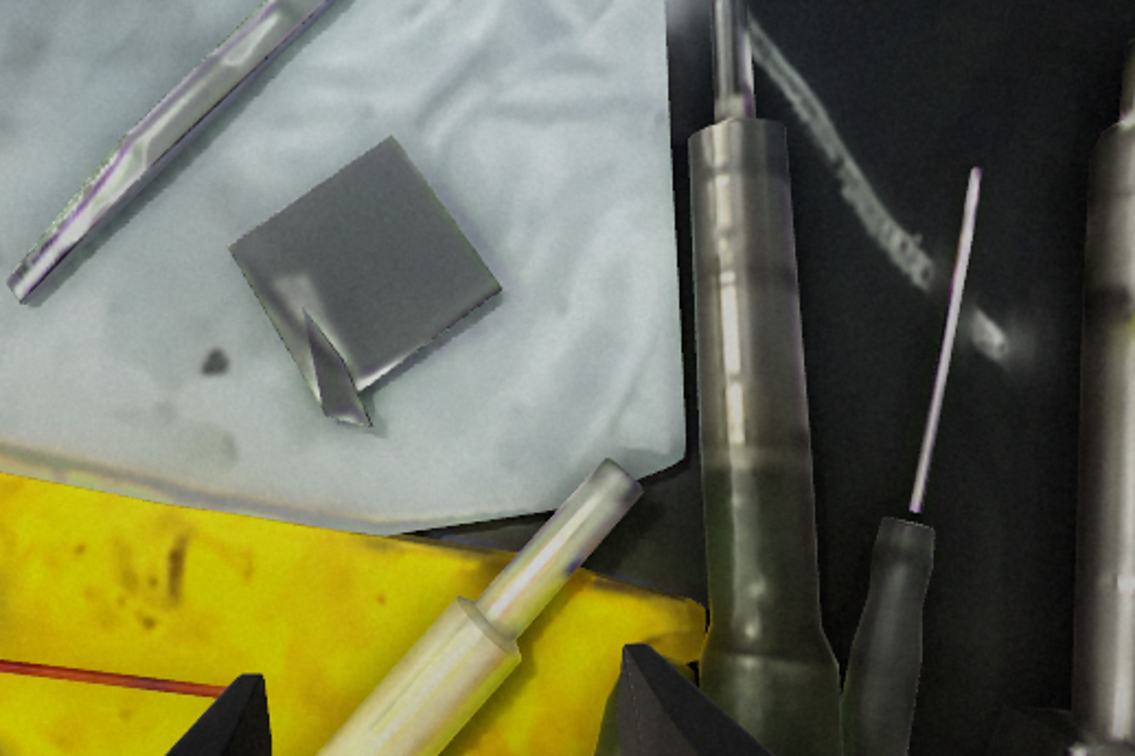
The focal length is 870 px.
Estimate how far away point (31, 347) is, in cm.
17.7
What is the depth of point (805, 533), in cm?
16.4
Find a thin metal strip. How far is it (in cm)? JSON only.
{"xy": [277, 12], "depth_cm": 17.4}
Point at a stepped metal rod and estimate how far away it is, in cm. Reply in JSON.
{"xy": [765, 614], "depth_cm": 16.2}
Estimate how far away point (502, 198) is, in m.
0.18
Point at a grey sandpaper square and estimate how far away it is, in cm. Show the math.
Pixel: (342, 248)
Endpoints: (284, 346), (457, 228)
Size in pixels = √((457 - 284)² + (346 - 228)²) = 209 px
Actual size ≈ 4.2 cm
Distance = focal length · actual size / size in pixels = 870 · 4.2 / 209 = 17.5 cm
